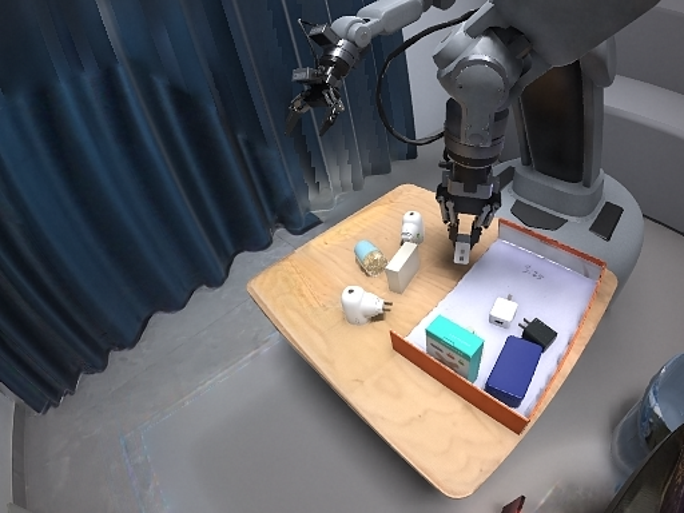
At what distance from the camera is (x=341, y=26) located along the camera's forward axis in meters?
0.636

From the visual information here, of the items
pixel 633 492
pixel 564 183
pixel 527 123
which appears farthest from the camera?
pixel 564 183

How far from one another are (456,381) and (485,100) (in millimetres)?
317

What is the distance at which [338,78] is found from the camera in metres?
0.660

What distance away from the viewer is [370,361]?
0.469 m

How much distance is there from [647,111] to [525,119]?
0.785m

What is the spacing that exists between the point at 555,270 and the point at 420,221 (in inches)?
10.39

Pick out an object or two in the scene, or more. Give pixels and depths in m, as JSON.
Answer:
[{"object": "white long charger", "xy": [458, 257], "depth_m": 0.508}, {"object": "white square charger", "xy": [501, 306], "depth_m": 0.452}, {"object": "white plug", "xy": [366, 309], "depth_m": 0.498}, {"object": "blue tin box", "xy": [510, 370], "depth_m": 0.367}, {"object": "white box", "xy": [401, 273], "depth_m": 0.528}]

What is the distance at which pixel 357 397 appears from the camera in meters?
0.429

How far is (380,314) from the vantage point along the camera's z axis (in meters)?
0.531

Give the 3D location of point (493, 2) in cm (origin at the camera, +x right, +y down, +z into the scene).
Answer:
(13.8, -23.1, 22.4)

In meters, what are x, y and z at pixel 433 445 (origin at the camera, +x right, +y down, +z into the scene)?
(0.110, 0.228, 0.353)

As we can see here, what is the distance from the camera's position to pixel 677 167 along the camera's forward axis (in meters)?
0.743

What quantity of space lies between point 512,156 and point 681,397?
4.088ft

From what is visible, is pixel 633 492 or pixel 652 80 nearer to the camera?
pixel 633 492

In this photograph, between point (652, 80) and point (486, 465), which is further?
point (652, 80)

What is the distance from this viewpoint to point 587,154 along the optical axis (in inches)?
23.42

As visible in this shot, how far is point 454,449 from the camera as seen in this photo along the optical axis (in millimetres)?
342
